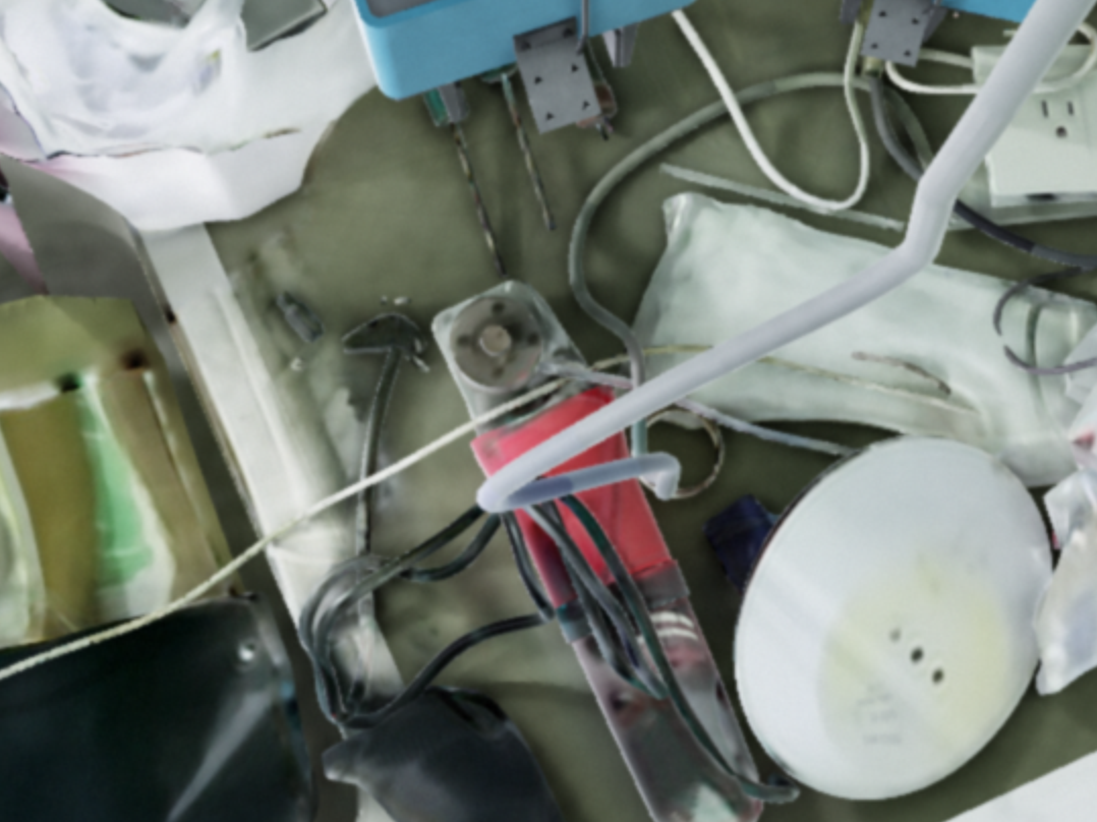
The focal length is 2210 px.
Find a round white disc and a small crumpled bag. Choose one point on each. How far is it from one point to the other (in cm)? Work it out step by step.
Round white disc: pixel (900, 542), depth ≈ 105.8 cm
Small crumpled bag: pixel (1087, 591), depth ≈ 106.2 cm
Offset across the image ≈ 9.4 cm
Depth offset = 106.2 − 105.8 = 0.4 cm
Total distance = √(offset across the image² + depth offset²) = √(9.4² + 0.4²) = 9.4 cm
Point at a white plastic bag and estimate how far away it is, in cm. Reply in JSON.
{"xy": [66, 45], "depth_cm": 106.7}
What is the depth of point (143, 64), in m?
1.06
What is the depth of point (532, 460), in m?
0.56
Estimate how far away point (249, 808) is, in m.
1.12
